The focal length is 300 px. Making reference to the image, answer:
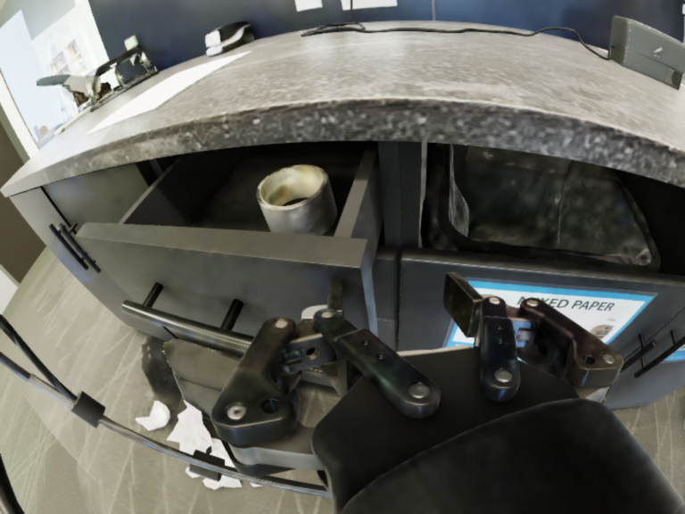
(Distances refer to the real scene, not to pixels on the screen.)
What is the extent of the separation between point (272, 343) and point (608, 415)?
10.1 cm

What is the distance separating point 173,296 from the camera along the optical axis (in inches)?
10.15

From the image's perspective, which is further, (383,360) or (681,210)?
(681,210)

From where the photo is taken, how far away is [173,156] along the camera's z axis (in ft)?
1.147

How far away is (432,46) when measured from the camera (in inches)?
11.87

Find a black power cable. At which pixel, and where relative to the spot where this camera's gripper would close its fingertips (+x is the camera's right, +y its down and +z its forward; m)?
(337,28), offset (-0.039, -0.442, 0.276)

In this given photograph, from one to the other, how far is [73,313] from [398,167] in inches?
77.39

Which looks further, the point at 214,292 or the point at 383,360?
the point at 214,292

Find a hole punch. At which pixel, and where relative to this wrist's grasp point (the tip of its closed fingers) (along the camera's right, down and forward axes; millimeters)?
[94, 73], offset (-840, -617, 447)

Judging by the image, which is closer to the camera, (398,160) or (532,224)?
(398,160)

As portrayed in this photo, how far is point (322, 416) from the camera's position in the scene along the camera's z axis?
839mm

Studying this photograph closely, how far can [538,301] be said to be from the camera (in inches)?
4.72

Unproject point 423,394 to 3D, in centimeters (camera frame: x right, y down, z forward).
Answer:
(2.1, 3.6, 7.1)

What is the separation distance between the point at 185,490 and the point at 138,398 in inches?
16.86

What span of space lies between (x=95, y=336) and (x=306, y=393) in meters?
1.161

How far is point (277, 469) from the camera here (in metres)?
0.076

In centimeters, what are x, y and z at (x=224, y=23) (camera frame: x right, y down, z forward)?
(-34.2, -67.5, 64.8)

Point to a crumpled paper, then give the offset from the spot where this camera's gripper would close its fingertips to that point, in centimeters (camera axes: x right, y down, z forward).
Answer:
(201, 439), offset (-46.3, 54.2, 56.9)

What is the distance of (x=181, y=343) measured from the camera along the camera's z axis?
75.6 cm

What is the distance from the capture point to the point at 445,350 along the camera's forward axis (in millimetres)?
101
